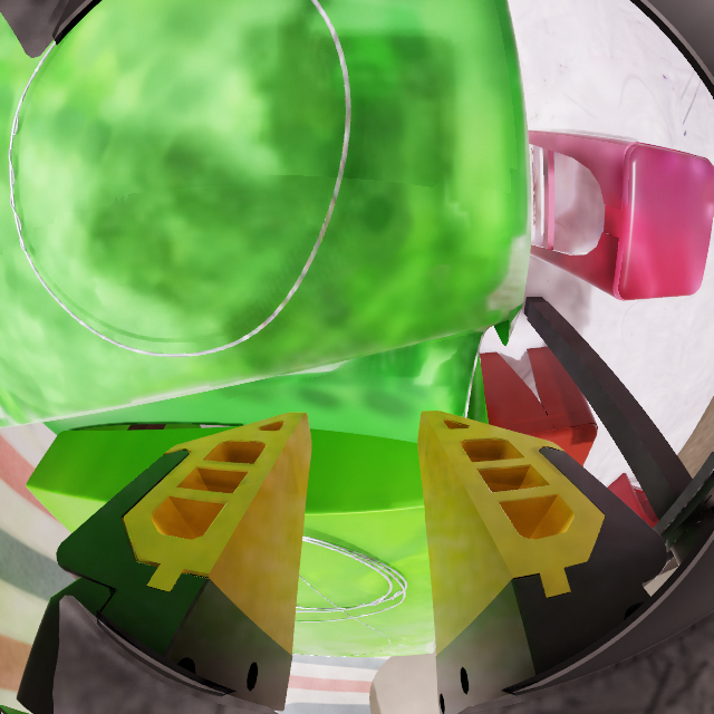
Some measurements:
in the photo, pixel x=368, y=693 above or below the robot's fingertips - below
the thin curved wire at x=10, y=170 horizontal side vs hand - left
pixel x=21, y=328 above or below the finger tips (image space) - above
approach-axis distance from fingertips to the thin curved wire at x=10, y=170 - 1.4 inches
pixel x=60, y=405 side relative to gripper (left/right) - left
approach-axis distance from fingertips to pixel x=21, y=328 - 1.6 inches
